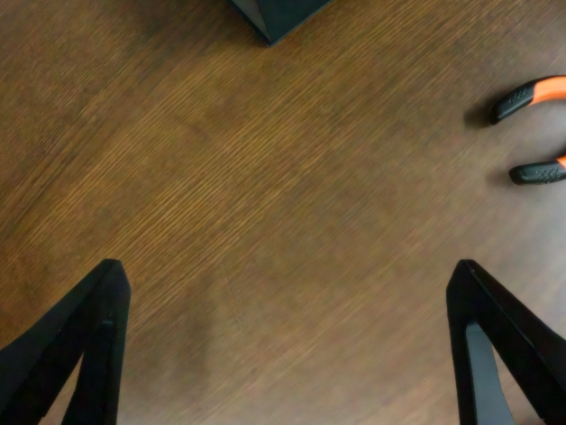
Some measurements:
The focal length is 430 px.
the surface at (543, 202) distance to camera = 20.8 cm
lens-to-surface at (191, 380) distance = 22.9 cm
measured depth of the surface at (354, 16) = 23.2 cm
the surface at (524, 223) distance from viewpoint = 20.9 cm
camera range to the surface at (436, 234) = 21.6 cm
